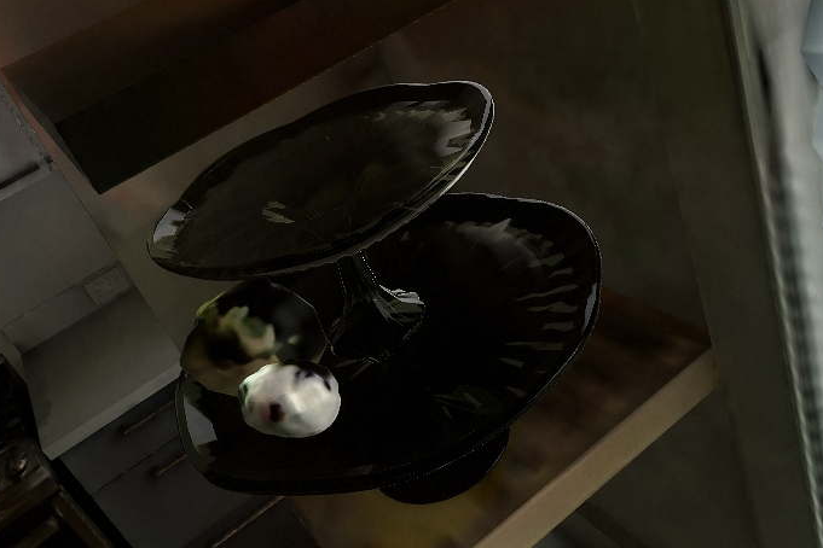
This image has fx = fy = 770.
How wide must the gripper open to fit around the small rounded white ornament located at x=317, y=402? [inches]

2.2 inches

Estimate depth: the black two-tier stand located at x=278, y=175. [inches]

19.5 inches

